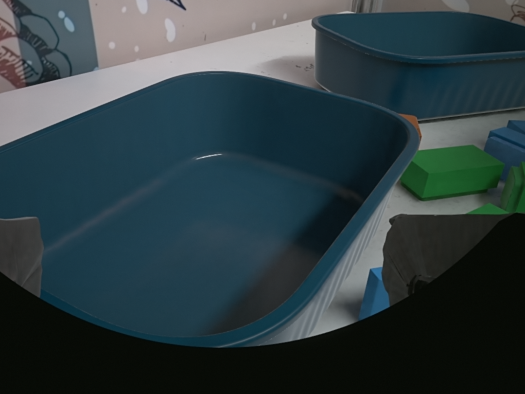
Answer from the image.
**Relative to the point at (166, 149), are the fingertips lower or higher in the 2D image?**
lower

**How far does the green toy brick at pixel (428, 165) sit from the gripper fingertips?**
303mm

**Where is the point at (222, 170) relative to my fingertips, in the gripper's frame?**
1mm right / 63mm down / 280mm forward

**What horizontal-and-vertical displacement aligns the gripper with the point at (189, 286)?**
15mm left / 90mm down

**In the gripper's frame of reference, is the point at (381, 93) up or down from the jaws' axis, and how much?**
22mm down

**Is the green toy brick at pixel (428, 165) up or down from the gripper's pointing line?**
down

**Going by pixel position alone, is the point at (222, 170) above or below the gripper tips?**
above

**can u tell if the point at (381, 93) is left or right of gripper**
right

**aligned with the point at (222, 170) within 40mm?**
no

